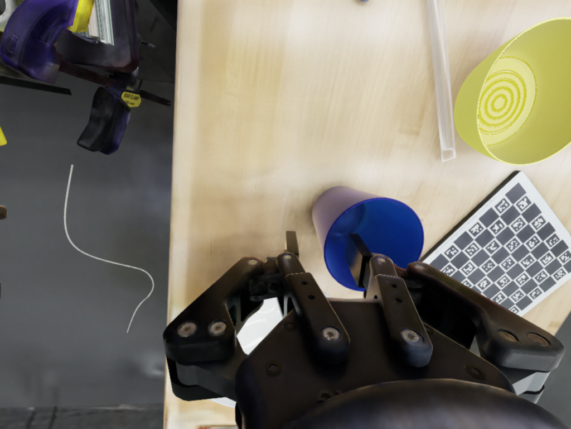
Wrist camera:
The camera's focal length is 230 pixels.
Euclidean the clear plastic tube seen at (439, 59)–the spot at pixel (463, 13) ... 5 centimeters
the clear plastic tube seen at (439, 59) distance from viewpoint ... 23 centimeters
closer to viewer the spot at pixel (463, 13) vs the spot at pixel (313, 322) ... The spot at pixel (313, 322)
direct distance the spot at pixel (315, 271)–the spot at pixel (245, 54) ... 25 centimeters
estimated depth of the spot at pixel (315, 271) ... 30 centimeters
